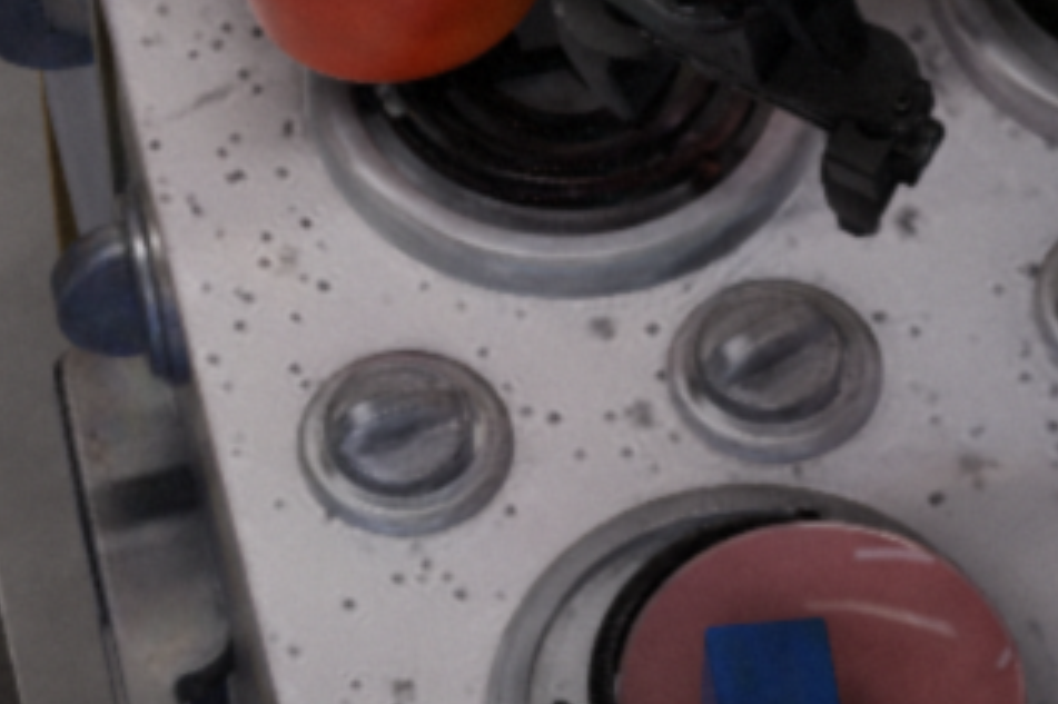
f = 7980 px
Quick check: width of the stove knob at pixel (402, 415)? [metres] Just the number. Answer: 0.04
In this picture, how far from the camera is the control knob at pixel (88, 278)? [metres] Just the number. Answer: 2.10
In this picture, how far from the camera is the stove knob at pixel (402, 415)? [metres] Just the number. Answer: 2.00
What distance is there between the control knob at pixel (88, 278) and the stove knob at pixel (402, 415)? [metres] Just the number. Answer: 0.14
